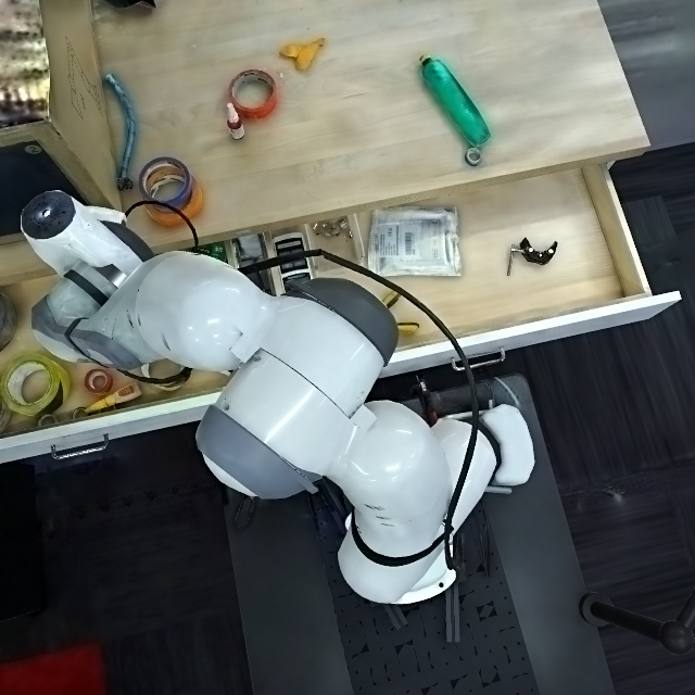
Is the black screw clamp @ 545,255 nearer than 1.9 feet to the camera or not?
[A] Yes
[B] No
B
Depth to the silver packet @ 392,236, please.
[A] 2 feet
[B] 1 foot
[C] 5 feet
C
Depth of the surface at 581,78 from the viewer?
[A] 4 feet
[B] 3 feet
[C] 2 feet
A
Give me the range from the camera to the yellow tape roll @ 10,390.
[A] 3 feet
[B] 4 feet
B
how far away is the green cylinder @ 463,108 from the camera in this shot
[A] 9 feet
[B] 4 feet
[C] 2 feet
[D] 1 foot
B
